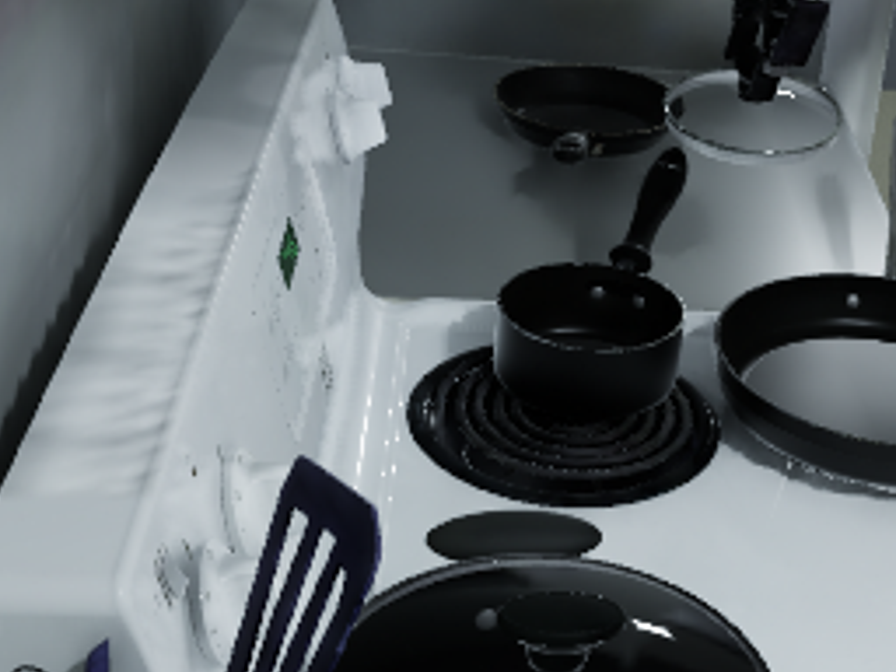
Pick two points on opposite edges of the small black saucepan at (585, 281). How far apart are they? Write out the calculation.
Actual size ≈ 12.4 cm
Edge pixels: (507, 280), (664, 284)
Apparent size = √((664 − 507)² + (284 − 280)²) = 157 px
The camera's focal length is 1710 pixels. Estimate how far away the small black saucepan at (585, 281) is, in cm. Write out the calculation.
Distance from the camera = focal length × actual size / apparent size = 1710 × 12.4 / 157 = 135.1 cm
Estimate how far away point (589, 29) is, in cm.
199.9
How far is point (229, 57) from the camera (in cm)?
112.6
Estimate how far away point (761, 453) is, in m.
1.28
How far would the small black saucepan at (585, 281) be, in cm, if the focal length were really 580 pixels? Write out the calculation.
Distance from the camera = focal length × actual size / apparent size = 580 × 12.4 / 157 = 45.8 cm
